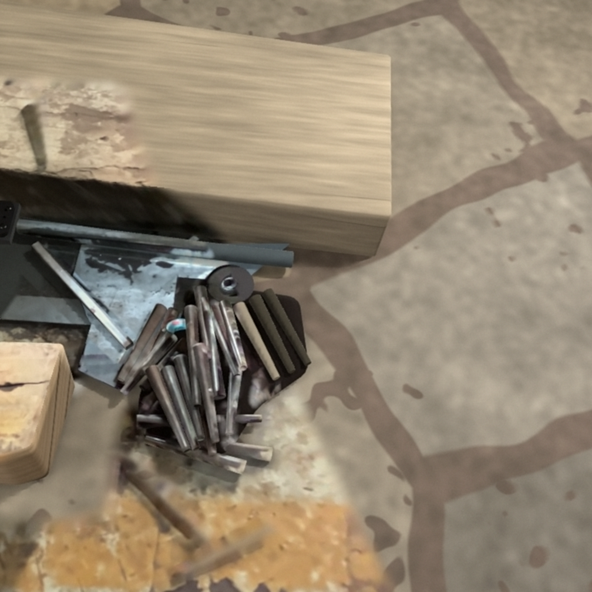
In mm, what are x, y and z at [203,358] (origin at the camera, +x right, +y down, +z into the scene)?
(-156, 105, 1208)

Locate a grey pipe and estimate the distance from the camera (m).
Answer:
(250,256), 1.360 m

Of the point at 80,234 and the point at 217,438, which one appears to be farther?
the point at 80,234

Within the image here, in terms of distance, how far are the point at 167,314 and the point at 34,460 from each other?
0.348 metres

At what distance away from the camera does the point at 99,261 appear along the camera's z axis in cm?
134.4

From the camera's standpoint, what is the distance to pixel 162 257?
1.366m

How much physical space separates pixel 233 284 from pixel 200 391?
0.241 m

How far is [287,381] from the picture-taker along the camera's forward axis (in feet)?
4.165

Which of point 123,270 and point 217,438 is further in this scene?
point 123,270

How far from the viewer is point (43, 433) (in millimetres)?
1066

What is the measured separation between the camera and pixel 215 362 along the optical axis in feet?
4.021

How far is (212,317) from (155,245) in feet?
0.625

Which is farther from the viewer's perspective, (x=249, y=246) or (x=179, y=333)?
(x=249, y=246)

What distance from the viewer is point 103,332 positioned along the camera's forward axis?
1267 mm

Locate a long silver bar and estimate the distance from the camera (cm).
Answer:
(92, 306), 127.6 cm

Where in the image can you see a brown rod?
(151,375)

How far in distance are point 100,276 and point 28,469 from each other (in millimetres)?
387

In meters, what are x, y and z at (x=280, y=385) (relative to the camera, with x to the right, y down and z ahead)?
(-0.027, 0.158, 1.263)

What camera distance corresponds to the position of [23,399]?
3.450ft

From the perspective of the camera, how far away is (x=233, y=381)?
121.2 centimetres

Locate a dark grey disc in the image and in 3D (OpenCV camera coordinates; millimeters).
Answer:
[228,287], at (-127, -15, 1340)
